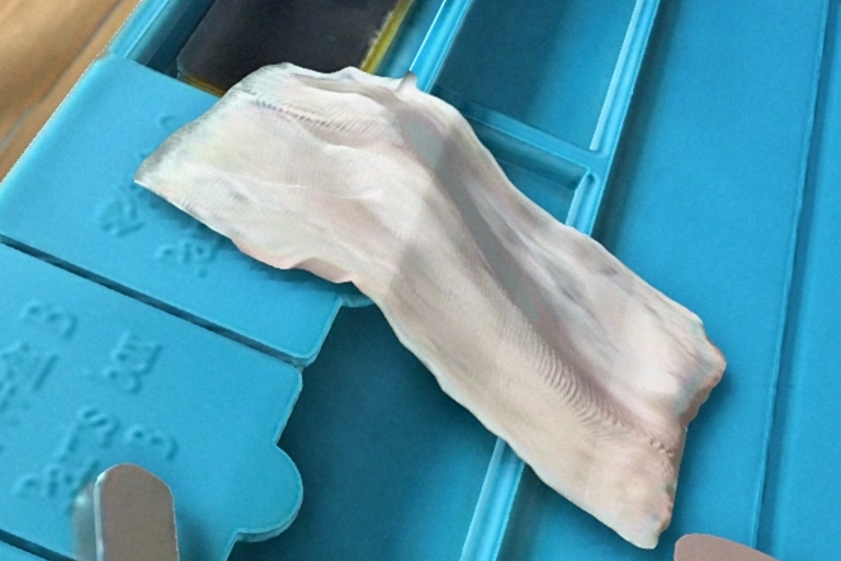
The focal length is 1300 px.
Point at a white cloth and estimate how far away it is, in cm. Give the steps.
Position in the image: (610, 356)
Edges: (227, 92), (687, 431)
Size in pixels = sqrt((687 - 227)^2 + (431 - 92)^2) = 571 px
Actual size ≈ 8.7 cm
Depth = focal length * actual size / size in pixels = 1300 * 8.7 / 571 = 19.8 cm
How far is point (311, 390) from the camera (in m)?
0.191
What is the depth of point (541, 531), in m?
0.187
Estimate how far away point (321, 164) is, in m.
0.196
